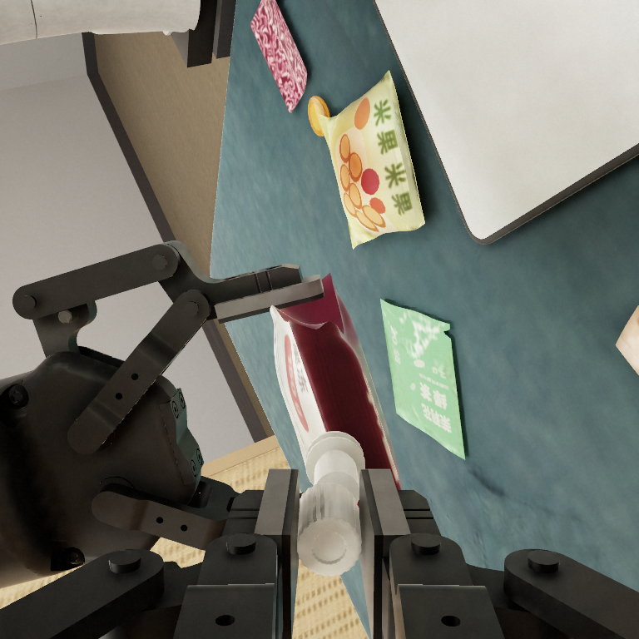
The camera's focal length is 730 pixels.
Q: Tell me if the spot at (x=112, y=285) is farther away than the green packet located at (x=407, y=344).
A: Nope.
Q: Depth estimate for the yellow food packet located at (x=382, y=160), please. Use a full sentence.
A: The yellow food packet located at (x=382, y=160) lies at roughly 17.3 inches from the camera.
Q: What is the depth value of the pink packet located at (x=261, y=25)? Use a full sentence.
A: The depth of the pink packet located at (x=261, y=25) is 22.8 inches.
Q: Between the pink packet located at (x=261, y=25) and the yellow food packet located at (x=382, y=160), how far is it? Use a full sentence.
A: The pink packet located at (x=261, y=25) lies at a distance from the yellow food packet located at (x=382, y=160) of about 8.5 inches.
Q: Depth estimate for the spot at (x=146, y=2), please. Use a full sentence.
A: From the viewpoint of this photo, the spot at (x=146, y=2) is 24.8 inches away.
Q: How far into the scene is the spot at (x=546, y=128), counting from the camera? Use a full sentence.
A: The range from the camera to the spot at (x=546, y=128) is 12.9 inches.
